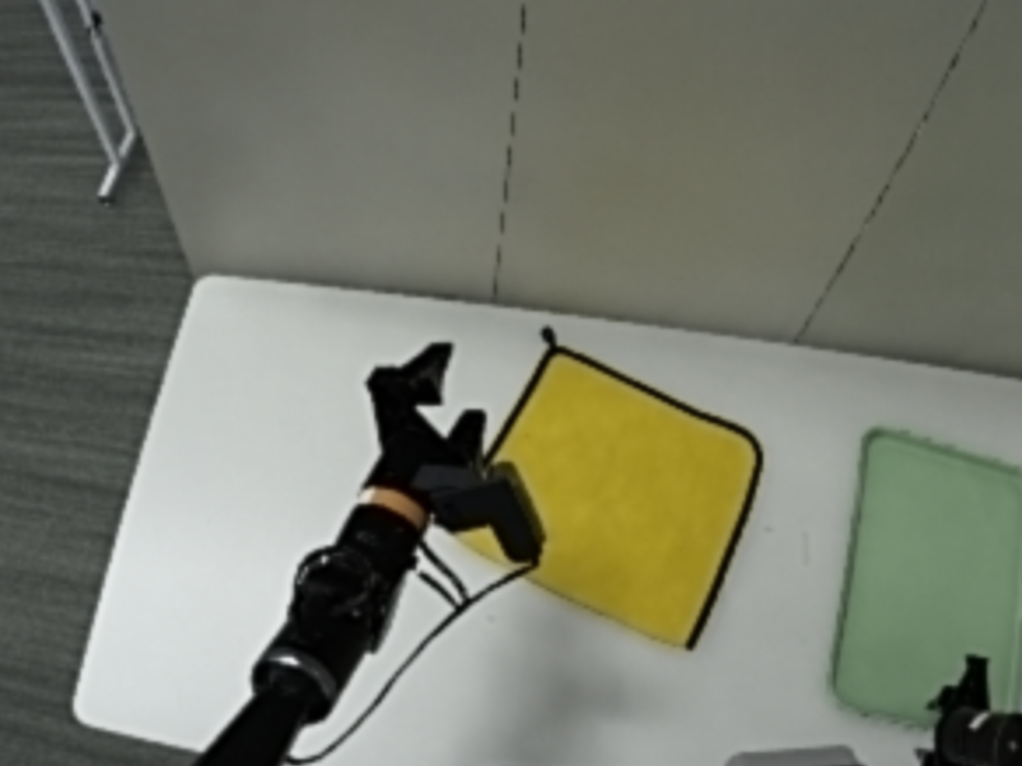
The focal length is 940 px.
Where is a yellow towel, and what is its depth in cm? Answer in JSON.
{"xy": [656, 501], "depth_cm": 103.9}
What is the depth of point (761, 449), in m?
1.06
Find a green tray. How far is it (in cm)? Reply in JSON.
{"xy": [974, 519], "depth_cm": 101.2}
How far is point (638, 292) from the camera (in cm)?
111.1
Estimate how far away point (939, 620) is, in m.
0.96
